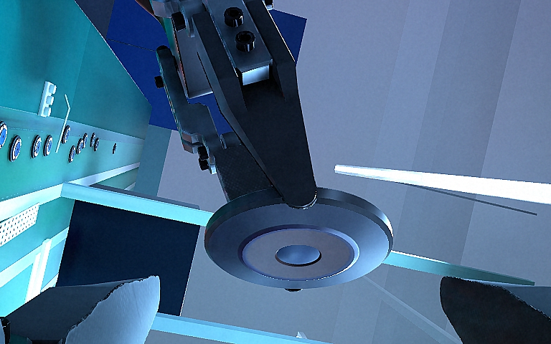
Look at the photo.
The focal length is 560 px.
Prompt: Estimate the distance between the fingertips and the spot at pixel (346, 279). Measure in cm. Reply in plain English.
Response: The straight-line distance between the gripper tips and the spot at pixel (346, 279) is 3.3 cm.

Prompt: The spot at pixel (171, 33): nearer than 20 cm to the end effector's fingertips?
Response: yep

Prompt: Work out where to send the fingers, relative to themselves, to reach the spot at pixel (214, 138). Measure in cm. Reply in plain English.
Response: To touch the spot at pixel (214, 138), the robot must shift its gripper 2.9 cm to the left, 3.6 cm up and 7.4 cm forward.

